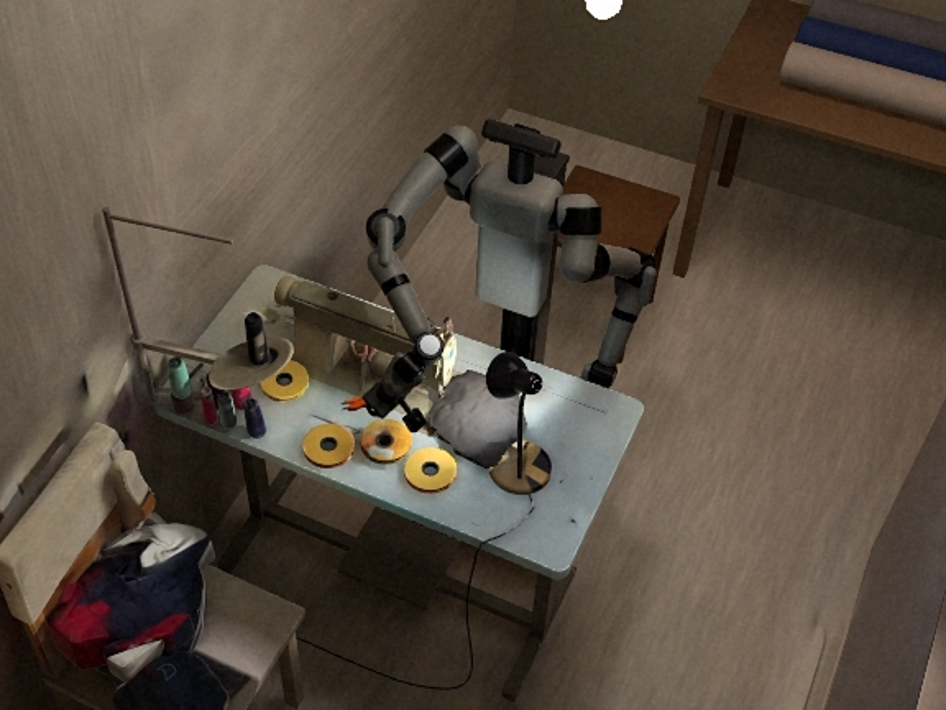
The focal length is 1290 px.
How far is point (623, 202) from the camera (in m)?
4.088
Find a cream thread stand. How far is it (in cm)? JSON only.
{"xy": [238, 377], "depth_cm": 290.9}
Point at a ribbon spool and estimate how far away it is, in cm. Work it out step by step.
Location: (445, 469)
Edge pixels: (404, 470), (456, 470)
Size in pixels = 456 - 404 = 52 px
Actual size ≈ 12.1 cm
Depth = focal length × actual size / size in pixels = 1290 × 12.1 / 52 = 300.2 cm
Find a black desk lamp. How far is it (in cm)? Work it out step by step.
Location: (532, 461)
Edge pixels: (517, 356), (520, 494)
Size in pixels = √((520 - 517)² + (494 - 356)²) = 138 px
Actual size ≈ 31.7 cm
Depth = focal length × actual size / size in pixels = 1290 × 31.7 / 138 = 296.3 cm
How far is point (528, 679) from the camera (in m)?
3.541
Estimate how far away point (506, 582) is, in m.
3.739
